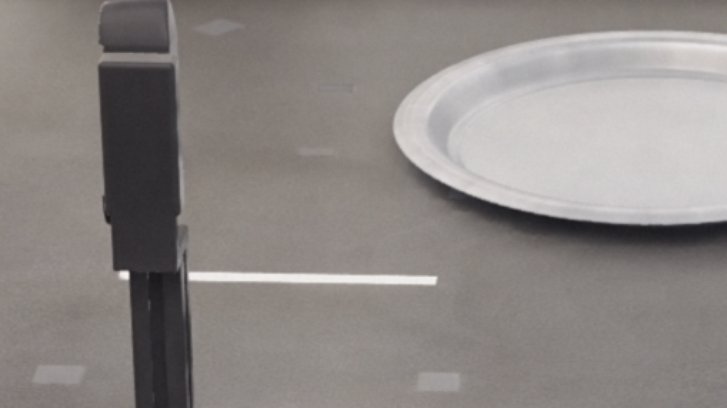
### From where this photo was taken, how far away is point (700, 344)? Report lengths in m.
roughly 1.66 m

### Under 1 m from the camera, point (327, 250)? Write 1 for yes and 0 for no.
0

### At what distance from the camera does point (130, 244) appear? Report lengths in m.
roughly 1.35 m

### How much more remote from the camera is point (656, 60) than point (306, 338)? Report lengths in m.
roughly 0.29 m

